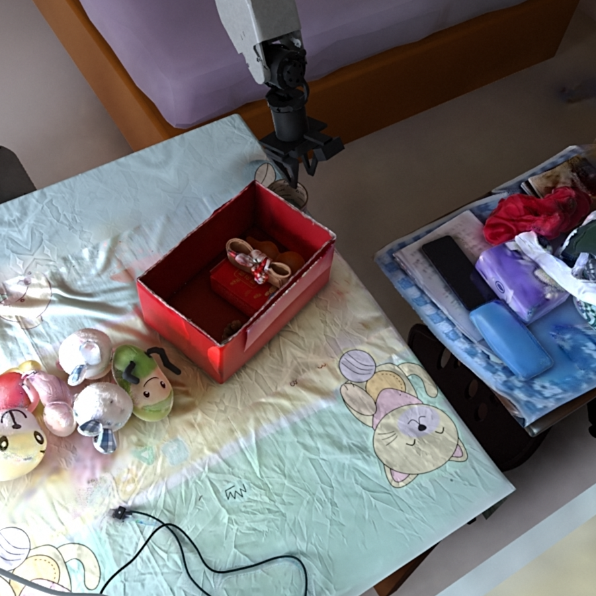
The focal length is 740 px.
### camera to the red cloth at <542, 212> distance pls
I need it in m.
1.34 metres.

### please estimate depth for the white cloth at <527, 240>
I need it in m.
1.31 metres.

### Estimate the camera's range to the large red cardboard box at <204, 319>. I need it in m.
1.24 metres.

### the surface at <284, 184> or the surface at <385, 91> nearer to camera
The surface at <284, 184>.

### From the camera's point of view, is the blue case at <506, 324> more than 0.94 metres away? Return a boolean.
True

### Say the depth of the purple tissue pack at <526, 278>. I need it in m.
1.27 metres.

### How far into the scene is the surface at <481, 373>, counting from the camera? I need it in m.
1.24 metres.

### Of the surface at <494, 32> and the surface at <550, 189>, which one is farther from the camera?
The surface at <494, 32>.

